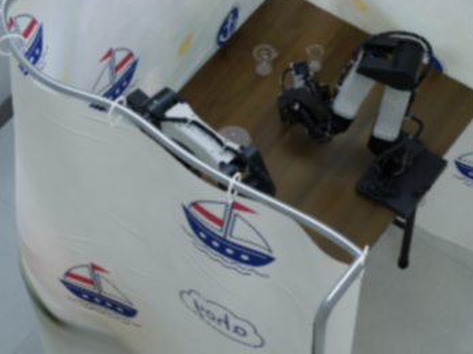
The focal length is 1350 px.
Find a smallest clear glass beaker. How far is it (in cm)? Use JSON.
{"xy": [316, 59], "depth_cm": 324.9}
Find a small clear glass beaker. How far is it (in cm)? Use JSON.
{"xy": [264, 56], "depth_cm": 328.5}
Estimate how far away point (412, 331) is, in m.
3.708
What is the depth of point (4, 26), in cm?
226.3
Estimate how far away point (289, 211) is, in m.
2.046
